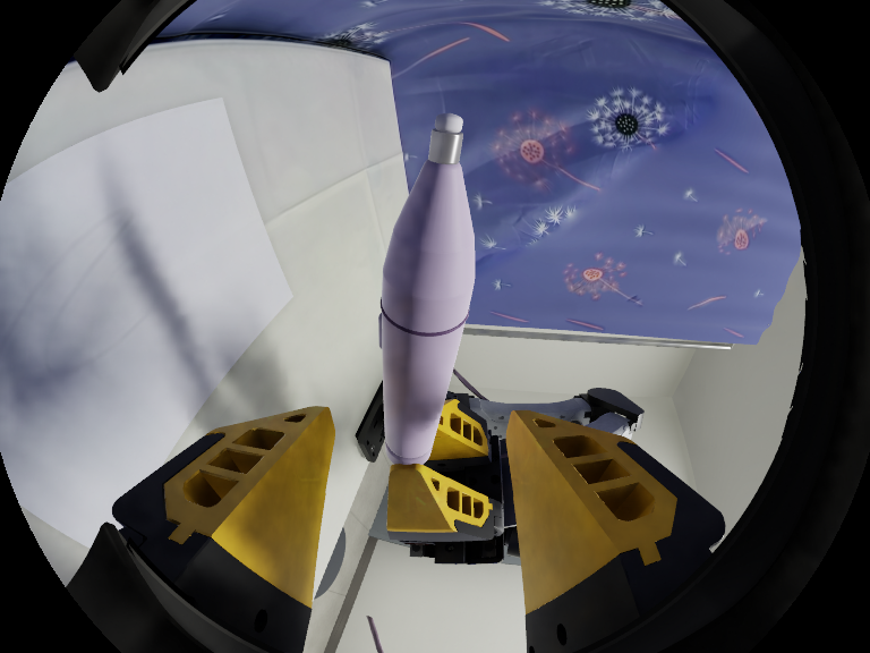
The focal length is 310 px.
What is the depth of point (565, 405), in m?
0.46
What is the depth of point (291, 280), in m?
0.29
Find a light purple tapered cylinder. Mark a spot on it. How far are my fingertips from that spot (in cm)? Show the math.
Where the fingertips would meet: pixel (418, 422), depth ~ 9.5 cm
Light purple tapered cylinder: pixel (412, 378), depth ~ 8.2 cm
Ahead = object depth - fingertip depth = 8.2 - 9.5 = -1.3 cm
Right of the fingertips ~ -0.1 cm
Down from the fingertips ~ -1.7 cm
Total distance = sqrt(ahead**2 + right**2 + down**2) = sqrt((-1.3)**2 + (-0.1)**2 + (-1.7)**2) = 2.1 cm
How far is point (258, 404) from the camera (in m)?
0.25
